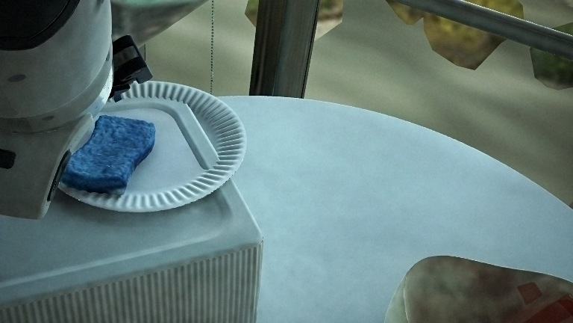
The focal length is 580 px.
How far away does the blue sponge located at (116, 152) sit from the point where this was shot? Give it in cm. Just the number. 60.0
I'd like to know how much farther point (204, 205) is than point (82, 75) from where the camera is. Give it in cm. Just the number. 34.0
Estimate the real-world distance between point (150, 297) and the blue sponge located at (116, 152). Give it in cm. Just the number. 16.0
